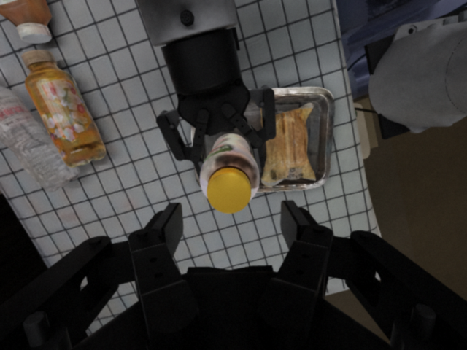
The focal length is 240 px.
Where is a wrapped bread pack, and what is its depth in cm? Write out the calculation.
Location: (292, 136)
Edges: (287, 111), (288, 179)
Apparent size = sqrt((288 - 287)**2 + (179 - 111)**2) = 68 px
Real size ~ 12.4 cm
Distance = focal length * real size / apparent size = 240 * 12.4 / 68 = 43.8 cm
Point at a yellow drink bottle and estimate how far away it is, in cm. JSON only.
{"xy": [47, 79], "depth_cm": 35.7}
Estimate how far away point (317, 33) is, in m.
0.400
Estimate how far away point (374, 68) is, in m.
0.408
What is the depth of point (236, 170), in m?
0.205
